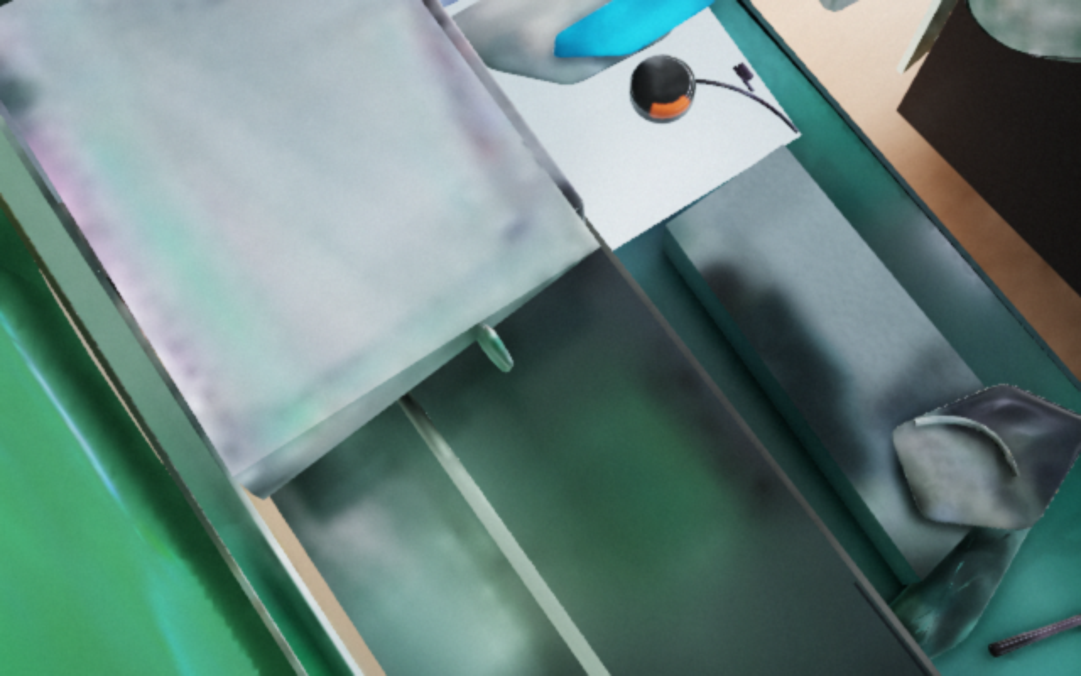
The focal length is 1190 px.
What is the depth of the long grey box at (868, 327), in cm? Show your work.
Actual size ≈ 37.0 cm
Edge pixels: (752, 165), (1012, 528)
Size in pixels = √((1012 − 752)² + (528 − 165)²) = 447 px
Depth = focal length × actual size ÷ size in pixels = 1190 × 37.0 ÷ 447 = 98.5 cm
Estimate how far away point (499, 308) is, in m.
0.67
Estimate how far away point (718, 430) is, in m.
0.73
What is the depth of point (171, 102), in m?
0.69
